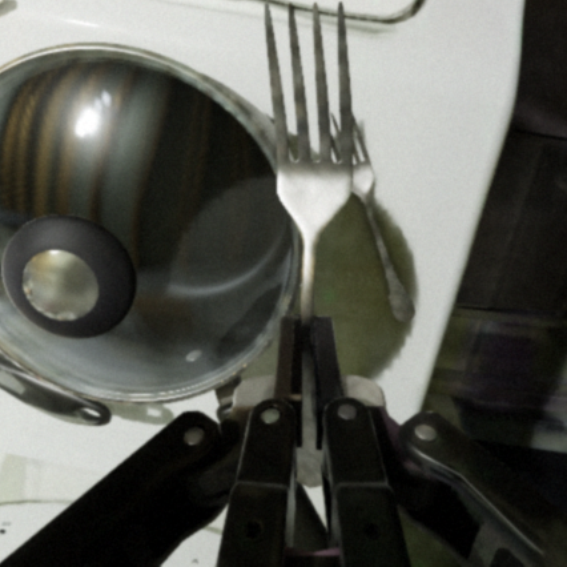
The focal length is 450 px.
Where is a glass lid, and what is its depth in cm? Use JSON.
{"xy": [44, 185], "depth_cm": 20.4}
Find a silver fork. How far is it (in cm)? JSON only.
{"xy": [305, 192], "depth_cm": 14.4}
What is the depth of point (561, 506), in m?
1.33
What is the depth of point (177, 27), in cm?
32.0
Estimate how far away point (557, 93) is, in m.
1.15
